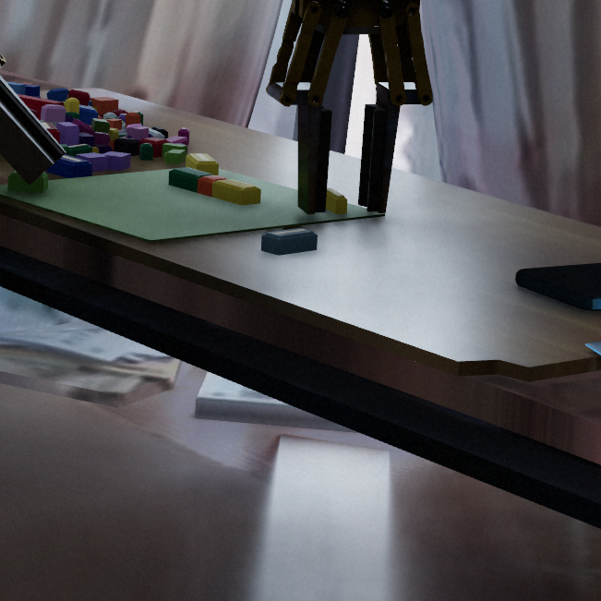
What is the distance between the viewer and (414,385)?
61.39 inches

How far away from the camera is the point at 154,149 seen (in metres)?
2.077

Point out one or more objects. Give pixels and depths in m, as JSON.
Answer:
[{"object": "blue-grey brick", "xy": [276, 242], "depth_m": 1.762}, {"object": "green rectangular sheet", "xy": [183, 205], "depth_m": 1.894}]

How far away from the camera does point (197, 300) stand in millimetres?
1714

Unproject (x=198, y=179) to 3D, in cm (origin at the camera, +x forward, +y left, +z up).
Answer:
(193.6, 6.8, 8.1)

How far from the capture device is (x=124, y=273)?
5.822 ft

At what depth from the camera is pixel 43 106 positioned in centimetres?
211.3

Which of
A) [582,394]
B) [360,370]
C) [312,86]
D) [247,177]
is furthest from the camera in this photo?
[247,177]

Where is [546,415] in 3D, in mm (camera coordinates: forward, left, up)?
(1475, -125, -58)

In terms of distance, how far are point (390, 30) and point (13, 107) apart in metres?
0.264

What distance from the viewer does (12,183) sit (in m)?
1.911

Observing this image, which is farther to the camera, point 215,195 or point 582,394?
point 215,195

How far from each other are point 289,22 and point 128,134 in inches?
11.31

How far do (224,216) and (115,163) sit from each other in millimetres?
180

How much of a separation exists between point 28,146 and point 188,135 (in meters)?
0.265

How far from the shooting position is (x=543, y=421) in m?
1.477

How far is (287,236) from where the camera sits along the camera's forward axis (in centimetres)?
176.6

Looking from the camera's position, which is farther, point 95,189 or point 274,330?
point 95,189
